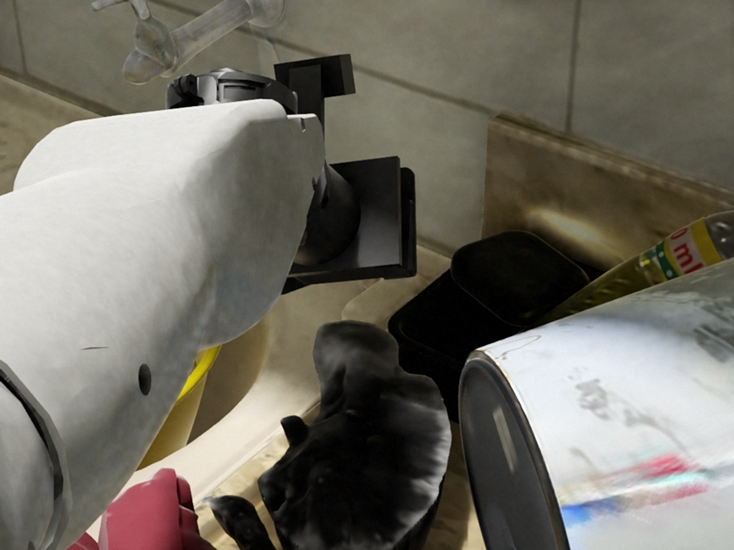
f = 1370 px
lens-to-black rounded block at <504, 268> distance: 0.97 metres
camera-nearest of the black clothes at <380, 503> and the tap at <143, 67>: The black clothes
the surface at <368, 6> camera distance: 1.04 metres
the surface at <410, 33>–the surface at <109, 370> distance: 0.66 metres
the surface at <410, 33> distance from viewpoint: 1.03 metres
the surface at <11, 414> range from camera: 0.38 metres
